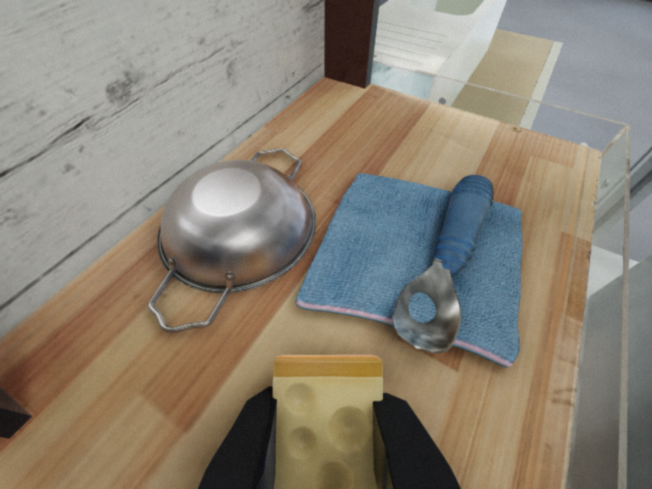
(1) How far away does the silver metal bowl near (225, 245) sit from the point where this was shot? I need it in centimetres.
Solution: approx. 15.9 cm
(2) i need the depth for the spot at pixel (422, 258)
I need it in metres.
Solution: approx. 0.173 m
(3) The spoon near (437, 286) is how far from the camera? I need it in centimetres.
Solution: approx. 16.0 cm
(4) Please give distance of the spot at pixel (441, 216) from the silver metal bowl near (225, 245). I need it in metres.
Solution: approx. 0.125 m
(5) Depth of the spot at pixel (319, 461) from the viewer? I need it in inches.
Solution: approx. 4.1 in
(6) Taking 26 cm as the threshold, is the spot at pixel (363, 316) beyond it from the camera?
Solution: no
